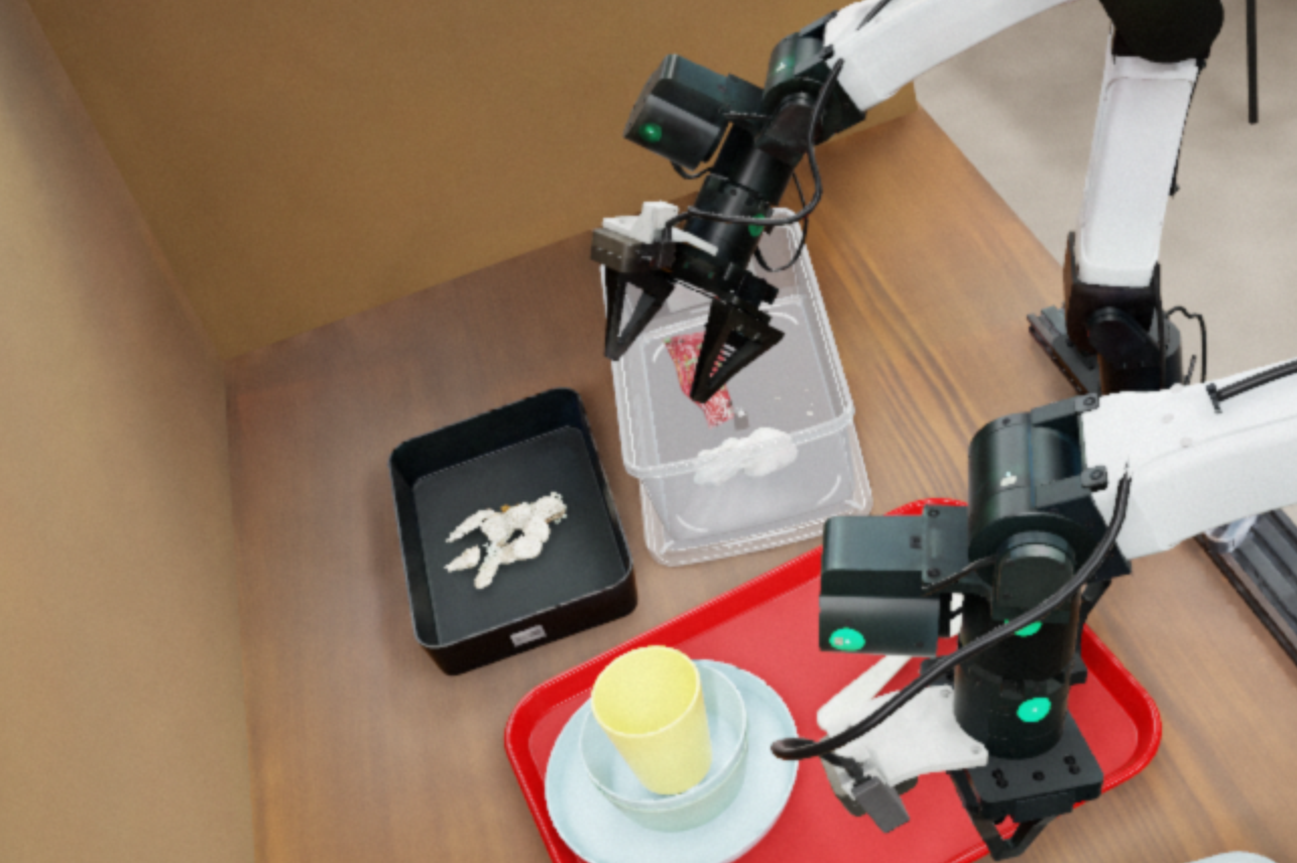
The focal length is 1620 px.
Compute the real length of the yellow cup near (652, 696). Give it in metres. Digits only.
0.1

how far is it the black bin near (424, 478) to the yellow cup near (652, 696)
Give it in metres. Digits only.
0.4

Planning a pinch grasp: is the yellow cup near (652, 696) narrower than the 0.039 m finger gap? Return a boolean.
false

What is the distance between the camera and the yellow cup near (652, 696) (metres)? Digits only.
1.2

